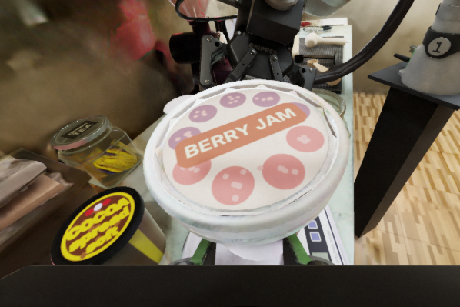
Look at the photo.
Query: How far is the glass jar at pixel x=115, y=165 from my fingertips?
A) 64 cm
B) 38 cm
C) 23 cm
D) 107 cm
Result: B)
